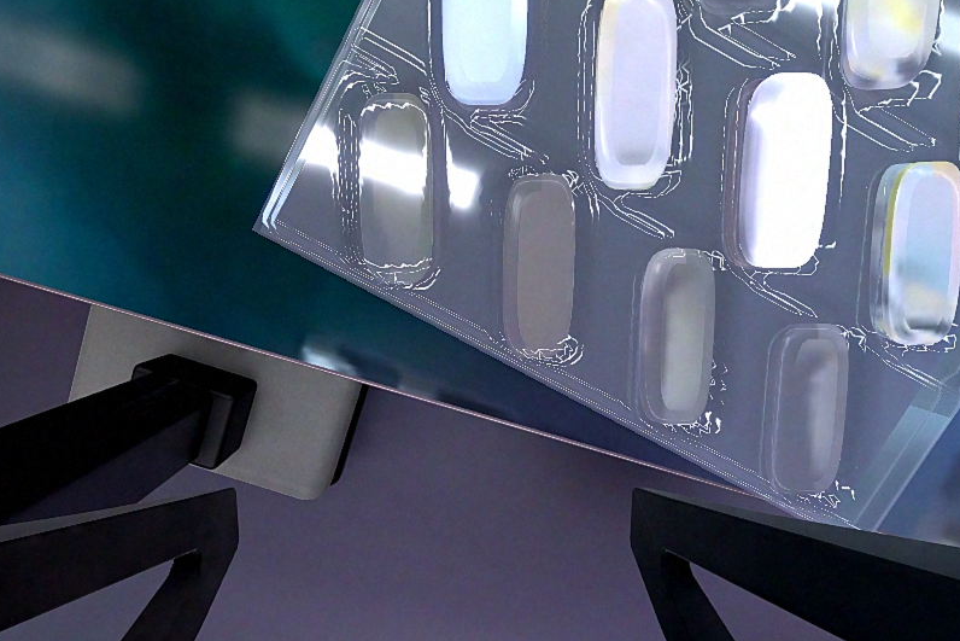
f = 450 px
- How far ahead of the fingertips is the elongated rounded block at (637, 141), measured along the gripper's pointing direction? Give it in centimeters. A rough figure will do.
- Around 7 centimetres.
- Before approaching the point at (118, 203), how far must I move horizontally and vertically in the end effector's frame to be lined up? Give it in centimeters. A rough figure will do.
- 13 centimetres left, 8 centimetres up.
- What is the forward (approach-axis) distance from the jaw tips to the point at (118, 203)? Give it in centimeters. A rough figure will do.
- Around 9 centimetres.
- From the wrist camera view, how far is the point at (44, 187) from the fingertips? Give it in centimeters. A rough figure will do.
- Around 21 centimetres.
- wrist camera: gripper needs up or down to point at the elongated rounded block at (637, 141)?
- Up.
